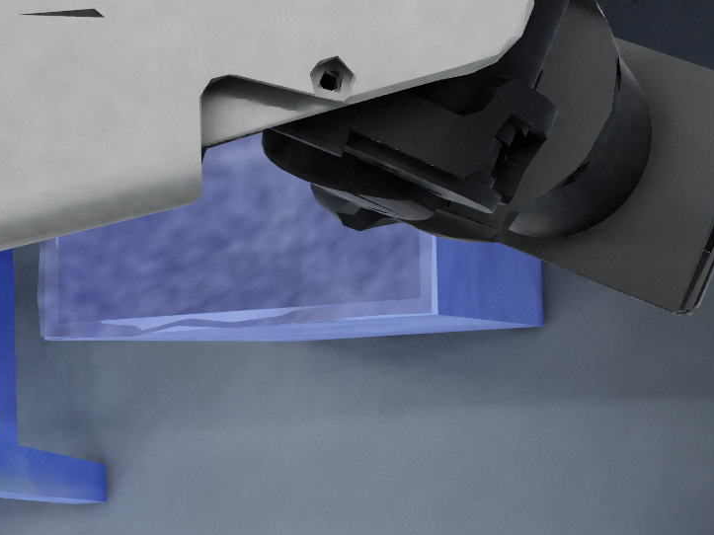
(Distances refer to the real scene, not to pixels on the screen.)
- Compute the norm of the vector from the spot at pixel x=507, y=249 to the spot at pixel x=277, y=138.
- about 105.9 centimeters
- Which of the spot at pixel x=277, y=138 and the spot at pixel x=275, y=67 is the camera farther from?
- the spot at pixel x=277, y=138
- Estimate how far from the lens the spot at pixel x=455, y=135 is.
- about 24.1 centimeters
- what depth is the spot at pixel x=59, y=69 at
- about 21.8 centimeters
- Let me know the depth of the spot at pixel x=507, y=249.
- about 130.7 centimeters
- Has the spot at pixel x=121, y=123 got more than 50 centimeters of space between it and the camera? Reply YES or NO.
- NO
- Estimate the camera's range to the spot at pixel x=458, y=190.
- about 24.9 centimeters
